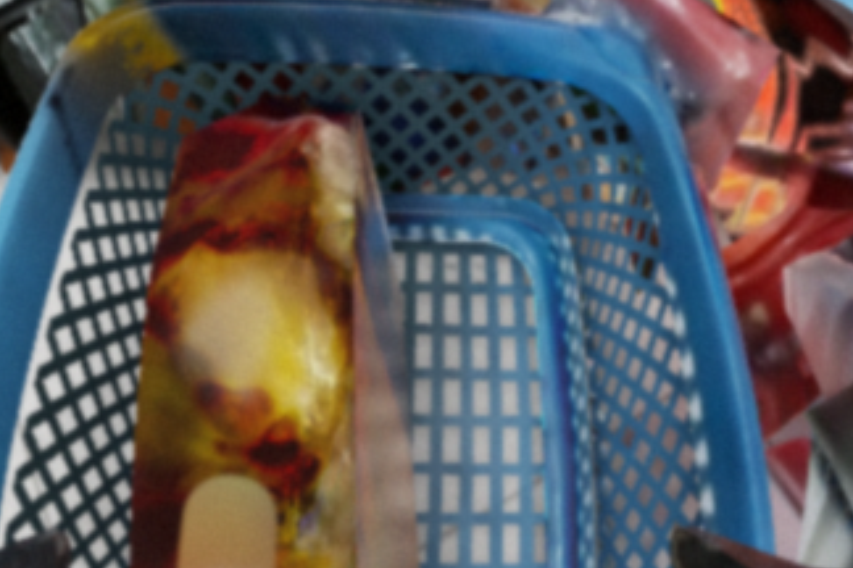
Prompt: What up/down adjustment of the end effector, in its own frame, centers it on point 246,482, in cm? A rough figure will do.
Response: The up/down move of the end effector in its own frame that lines it up with point 246,482 is 4 cm down.

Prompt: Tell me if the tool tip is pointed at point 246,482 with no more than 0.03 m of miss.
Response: nope

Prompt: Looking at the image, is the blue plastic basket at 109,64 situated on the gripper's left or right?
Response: Pretty sure it's left.

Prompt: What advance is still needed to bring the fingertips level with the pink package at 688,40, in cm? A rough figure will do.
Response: Roughly 16 cm ahead of the tips.

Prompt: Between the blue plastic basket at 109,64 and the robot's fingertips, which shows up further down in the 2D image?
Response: In the 2D image, the robot's fingertips appear further down.

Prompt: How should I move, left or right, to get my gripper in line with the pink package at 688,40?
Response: Going by the photo, right.

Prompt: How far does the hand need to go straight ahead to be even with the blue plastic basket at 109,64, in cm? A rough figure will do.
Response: 22 cm along the approach axis.

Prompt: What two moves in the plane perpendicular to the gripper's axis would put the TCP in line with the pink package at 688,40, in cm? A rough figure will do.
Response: Go 14 cm to the right and 13 cm up.

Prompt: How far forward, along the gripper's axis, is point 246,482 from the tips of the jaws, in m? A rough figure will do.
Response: Around 0.11 m to go.

